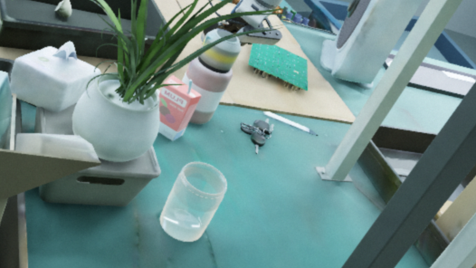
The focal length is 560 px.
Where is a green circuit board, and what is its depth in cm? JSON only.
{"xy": [273, 64], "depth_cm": 155.6}
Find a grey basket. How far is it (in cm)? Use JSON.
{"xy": [89, 195], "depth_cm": 85.5}
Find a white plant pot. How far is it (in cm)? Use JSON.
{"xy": [99, 114], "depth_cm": 79.4}
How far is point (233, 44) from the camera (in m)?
1.119
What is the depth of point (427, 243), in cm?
112.8
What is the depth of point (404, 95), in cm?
188.5
